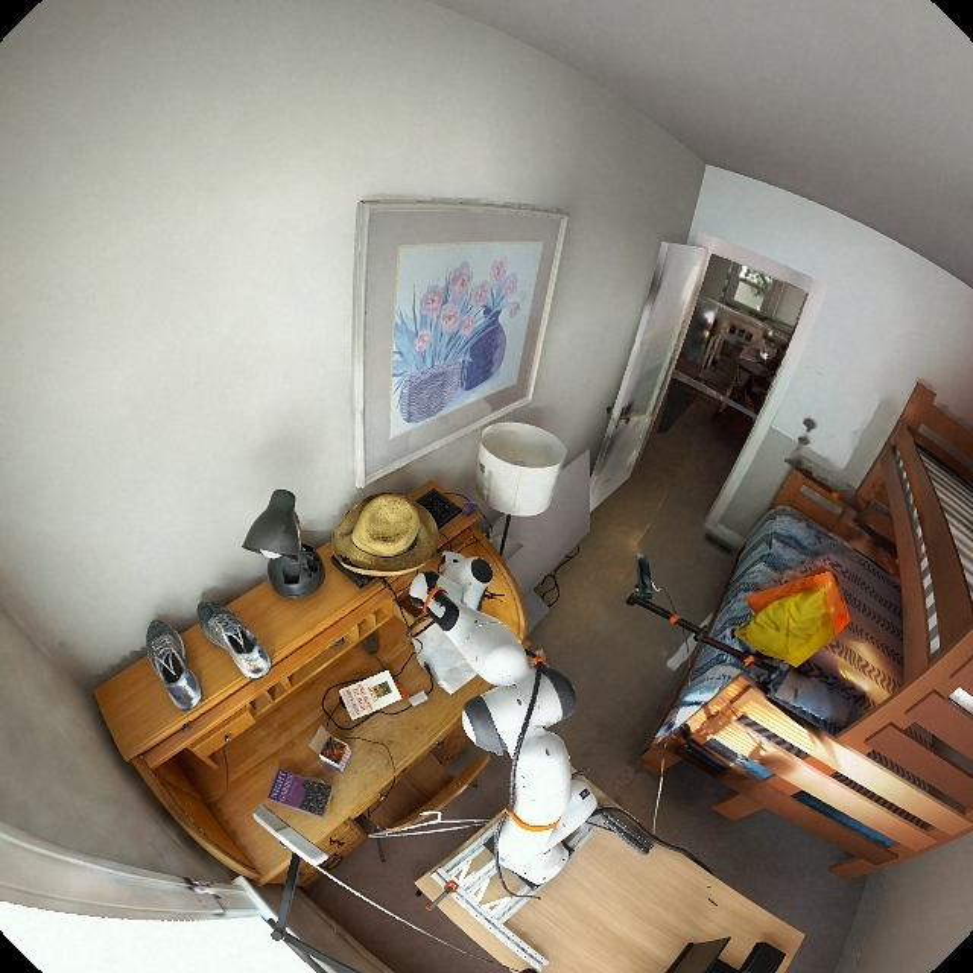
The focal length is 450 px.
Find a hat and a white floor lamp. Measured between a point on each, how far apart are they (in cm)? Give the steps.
Hat: pixel (396, 523), depth ≈ 123.9 cm
White floor lamp: pixel (520, 490), depth ≈ 159.2 cm
Gap in the image plane ≈ 38.2 cm
Depth gap = 159.2 - 123.9 = 35.3 cm
Distance = sqrt(gap in the image plane^2 + depth gap^2) = sqrt(38.2^2 + 35.3^2) = 52.0 cm
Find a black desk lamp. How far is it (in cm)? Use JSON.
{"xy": [271, 526], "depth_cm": 79.9}
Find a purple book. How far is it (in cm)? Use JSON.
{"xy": [315, 800], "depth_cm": 98.6}
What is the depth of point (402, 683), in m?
1.40
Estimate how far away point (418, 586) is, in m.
1.07
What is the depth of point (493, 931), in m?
0.78
